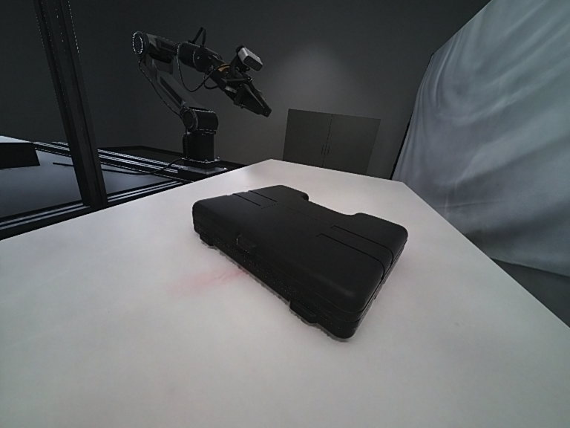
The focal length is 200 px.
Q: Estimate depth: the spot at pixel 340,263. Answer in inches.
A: about 8.0 inches
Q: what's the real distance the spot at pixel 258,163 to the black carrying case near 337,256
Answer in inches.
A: about 32.5 inches
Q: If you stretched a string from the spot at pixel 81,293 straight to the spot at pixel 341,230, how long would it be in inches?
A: about 11.5 inches
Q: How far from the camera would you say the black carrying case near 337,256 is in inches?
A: about 8.4 inches
